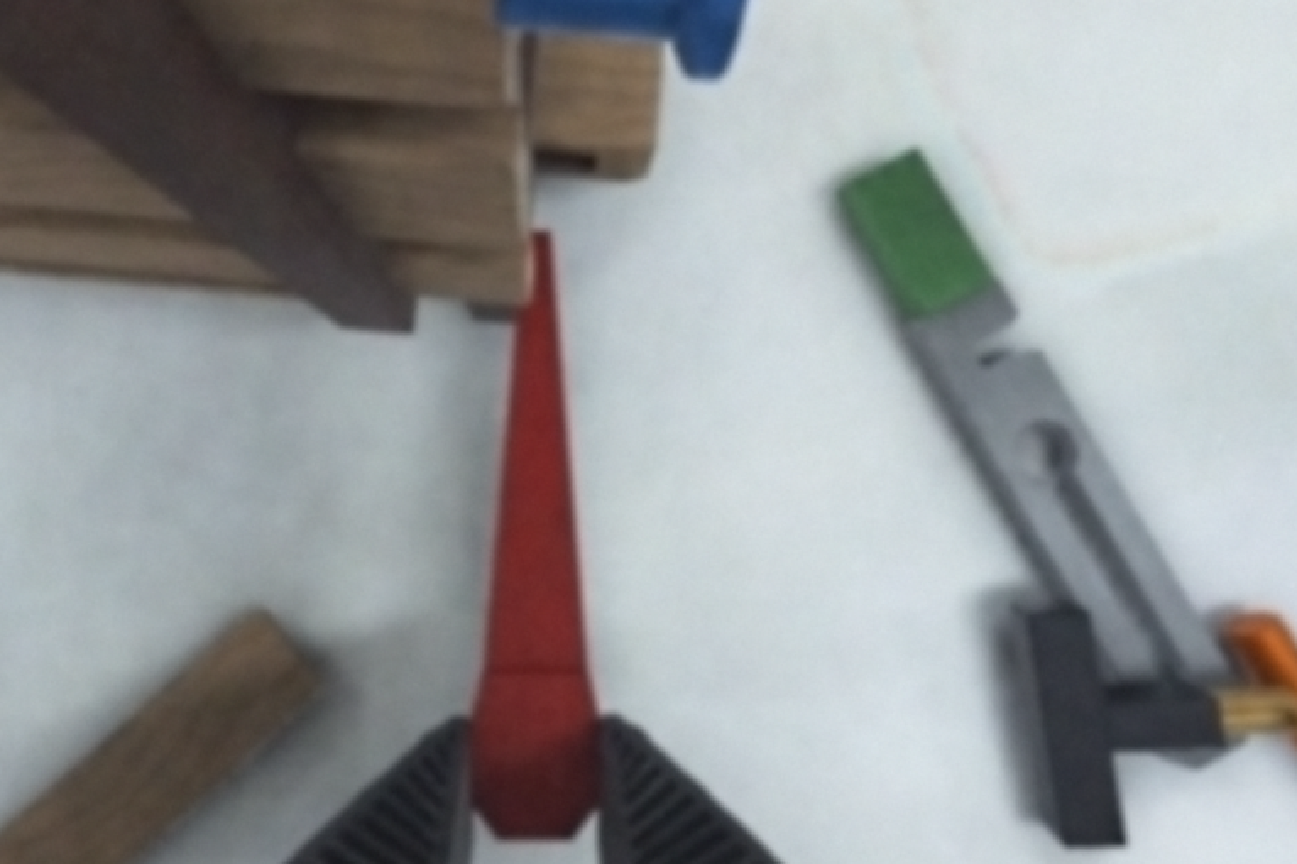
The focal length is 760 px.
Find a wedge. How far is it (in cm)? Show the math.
Location: (526, 749)
Endpoints: (535, 230), (535, 842)
Span in pixels = 842 - 230 = 612 px
True span ≈ 10.3 cm
Distance = focal length · true span / span in pixels = 760 · 10.3 / 612 = 12.8 cm
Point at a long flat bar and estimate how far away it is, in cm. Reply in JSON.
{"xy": [919, 240], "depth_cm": 16.7}
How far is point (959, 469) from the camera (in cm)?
17.0
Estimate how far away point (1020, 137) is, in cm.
18.3
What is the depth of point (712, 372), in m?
0.174
